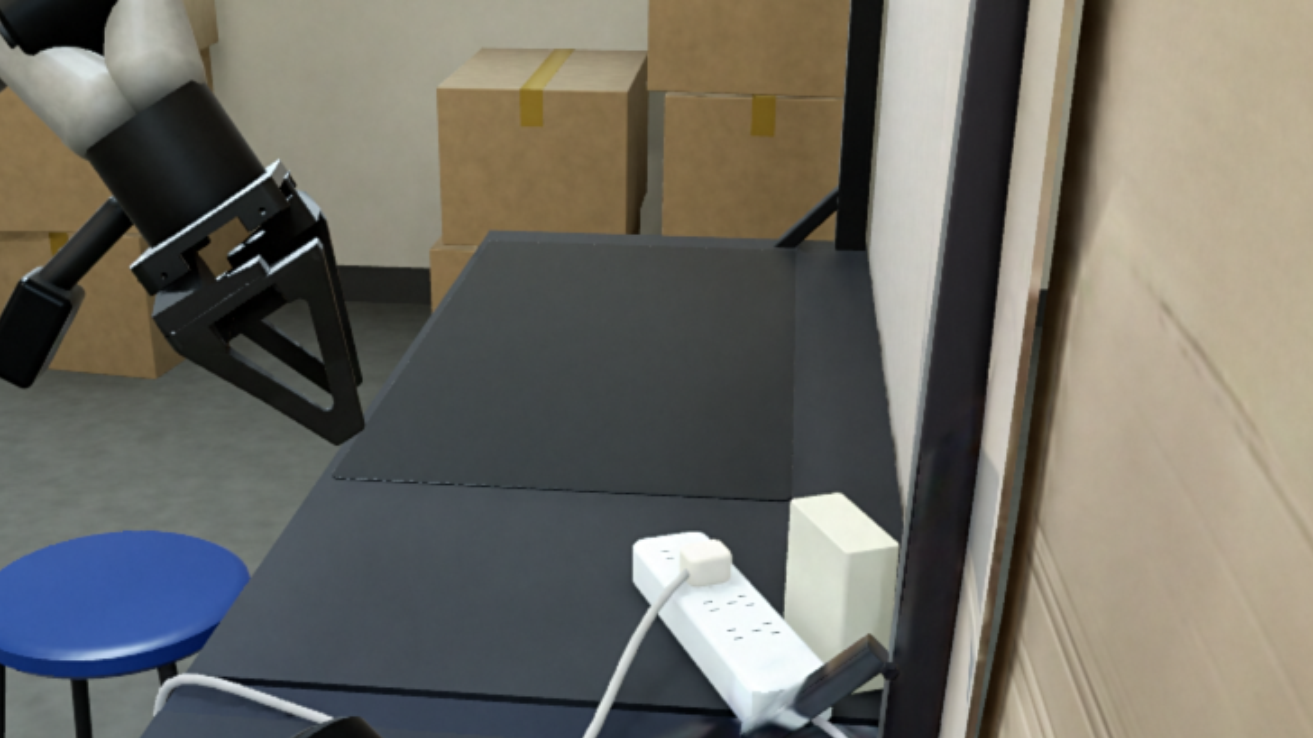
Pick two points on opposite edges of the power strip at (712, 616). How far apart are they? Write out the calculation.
Actual size ≈ 6.7 cm
Edge pixels: (679, 642), (751, 586)
Apparent size = √((751 − 679)² + (642 − 586)²) = 91 px
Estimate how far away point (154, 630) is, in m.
1.760
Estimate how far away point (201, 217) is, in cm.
62.2
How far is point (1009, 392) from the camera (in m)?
0.787
